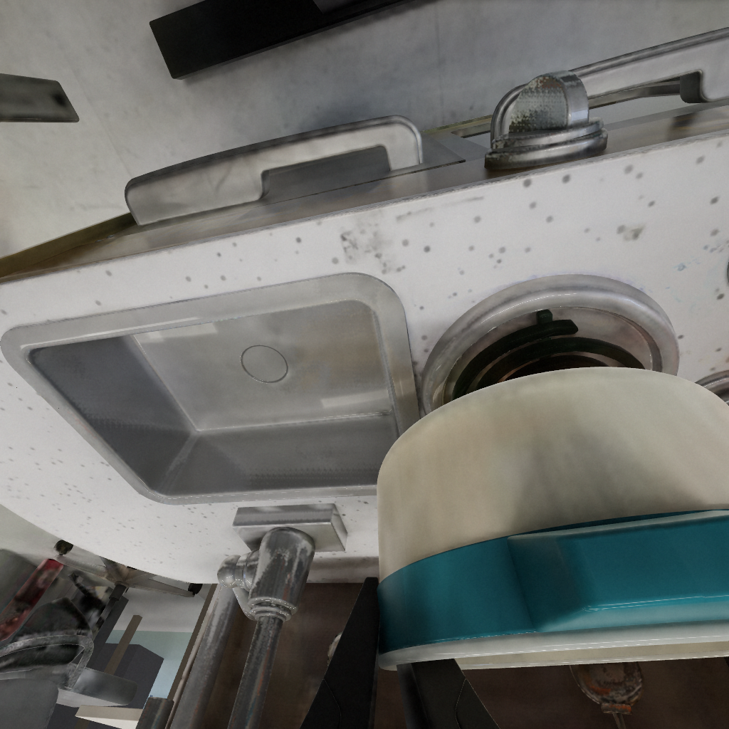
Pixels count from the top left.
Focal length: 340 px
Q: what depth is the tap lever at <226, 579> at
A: 275 millimetres
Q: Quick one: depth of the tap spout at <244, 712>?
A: 205 millimetres
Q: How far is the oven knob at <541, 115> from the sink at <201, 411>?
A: 339 millimetres
